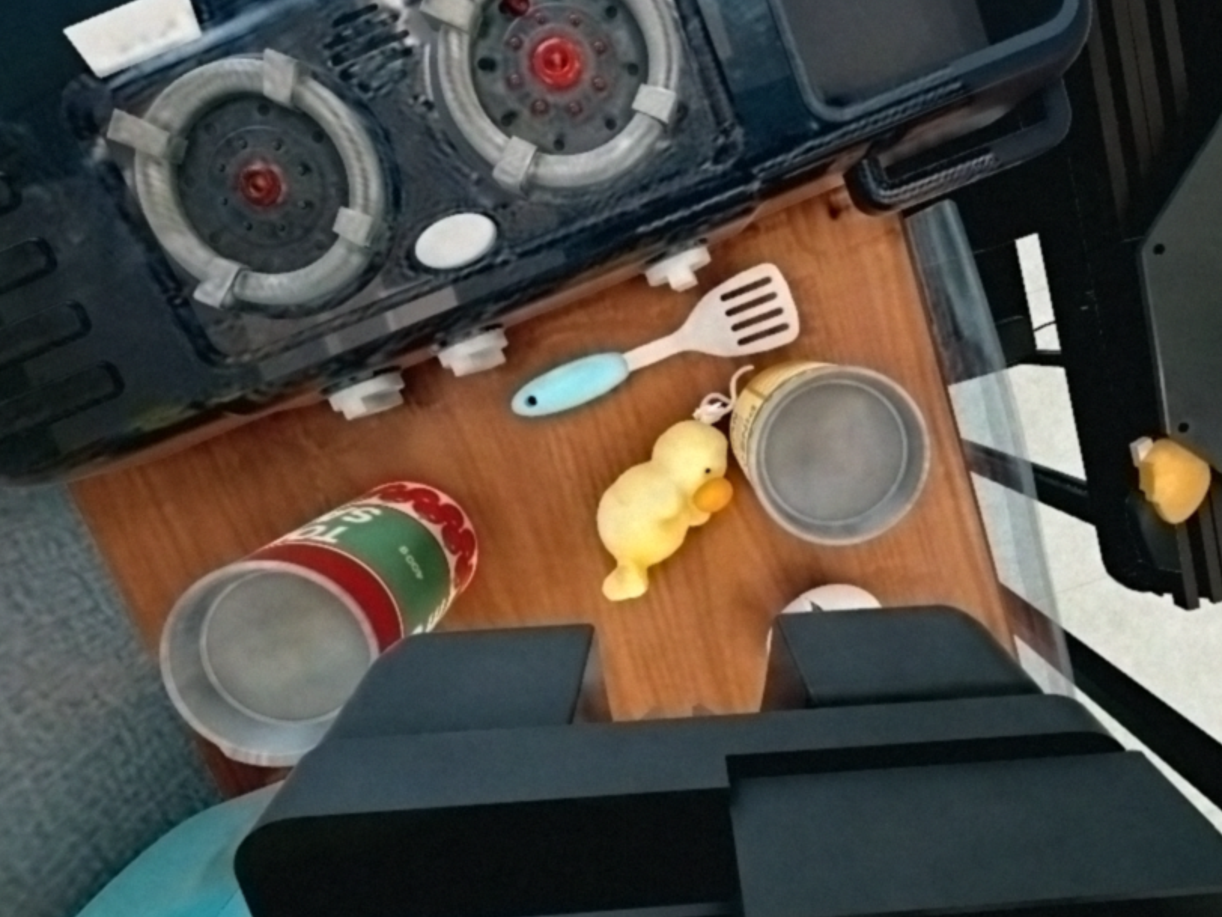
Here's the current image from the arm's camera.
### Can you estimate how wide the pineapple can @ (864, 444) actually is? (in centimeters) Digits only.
7.2

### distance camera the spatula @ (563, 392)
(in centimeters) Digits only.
21.4

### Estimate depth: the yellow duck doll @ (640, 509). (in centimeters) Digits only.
19.1

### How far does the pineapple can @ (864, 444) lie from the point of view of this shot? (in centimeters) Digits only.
18.0

